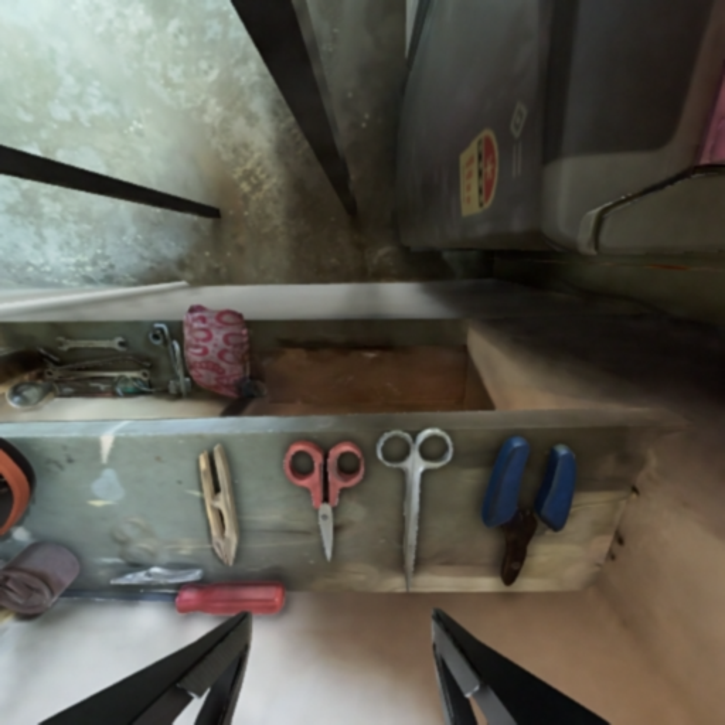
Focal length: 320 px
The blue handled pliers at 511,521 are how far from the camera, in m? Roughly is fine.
0.27 meters.

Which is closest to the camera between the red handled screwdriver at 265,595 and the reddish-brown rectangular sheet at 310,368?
The red handled screwdriver.

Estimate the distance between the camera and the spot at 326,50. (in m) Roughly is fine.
1.26 meters.

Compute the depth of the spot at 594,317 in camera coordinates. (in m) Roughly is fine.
0.64 meters.

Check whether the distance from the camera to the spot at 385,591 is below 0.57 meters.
Yep.

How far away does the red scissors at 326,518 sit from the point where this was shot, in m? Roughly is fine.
0.28 meters.

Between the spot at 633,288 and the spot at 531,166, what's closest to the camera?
The spot at 531,166.

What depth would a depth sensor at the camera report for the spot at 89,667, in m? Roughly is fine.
0.26 meters.

